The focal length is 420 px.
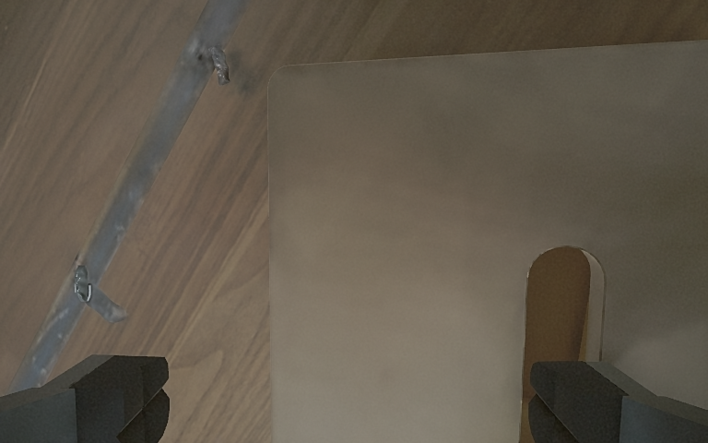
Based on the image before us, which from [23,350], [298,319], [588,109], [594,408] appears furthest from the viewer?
[23,350]

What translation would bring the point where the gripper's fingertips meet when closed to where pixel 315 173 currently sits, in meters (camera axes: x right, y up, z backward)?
(-0.009, 0.049, -0.017)

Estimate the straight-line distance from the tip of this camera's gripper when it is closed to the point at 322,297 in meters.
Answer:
0.03

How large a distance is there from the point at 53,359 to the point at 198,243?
140 mm

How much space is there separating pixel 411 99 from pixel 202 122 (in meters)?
0.17

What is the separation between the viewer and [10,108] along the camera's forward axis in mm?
270

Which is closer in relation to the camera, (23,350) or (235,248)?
(235,248)

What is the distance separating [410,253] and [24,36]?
0.30 meters

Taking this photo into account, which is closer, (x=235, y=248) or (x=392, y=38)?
(x=392, y=38)

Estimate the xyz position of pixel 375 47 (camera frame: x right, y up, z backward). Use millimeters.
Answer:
(11, 89, -212)

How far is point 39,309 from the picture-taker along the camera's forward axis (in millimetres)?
279

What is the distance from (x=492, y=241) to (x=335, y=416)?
0.06 meters

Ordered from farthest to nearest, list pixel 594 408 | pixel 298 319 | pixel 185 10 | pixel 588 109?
pixel 185 10 > pixel 298 319 > pixel 588 109 > pixel 594 408

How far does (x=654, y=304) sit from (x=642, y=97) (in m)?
0.05

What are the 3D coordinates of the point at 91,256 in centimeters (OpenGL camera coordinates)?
(-16.7, -2.2, -26.5)

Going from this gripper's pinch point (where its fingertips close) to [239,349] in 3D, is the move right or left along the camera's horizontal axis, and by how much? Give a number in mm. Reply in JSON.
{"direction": "left", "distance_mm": 67}

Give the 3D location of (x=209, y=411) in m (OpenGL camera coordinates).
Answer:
(-0.089, -0.116, -0.255)

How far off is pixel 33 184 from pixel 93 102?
0.233 feet

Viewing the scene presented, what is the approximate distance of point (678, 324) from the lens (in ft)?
0.30

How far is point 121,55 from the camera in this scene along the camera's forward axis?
24.7 centimetres

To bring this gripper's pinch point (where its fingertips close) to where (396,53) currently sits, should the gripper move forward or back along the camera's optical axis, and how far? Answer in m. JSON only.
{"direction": "forward", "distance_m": 0.118}

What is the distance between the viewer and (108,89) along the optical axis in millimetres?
251

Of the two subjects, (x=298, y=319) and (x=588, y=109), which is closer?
(x=588, y=109)

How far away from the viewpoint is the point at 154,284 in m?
0.26

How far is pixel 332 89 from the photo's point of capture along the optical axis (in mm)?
106

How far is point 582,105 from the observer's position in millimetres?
93

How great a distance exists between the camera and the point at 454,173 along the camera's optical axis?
10.1cm
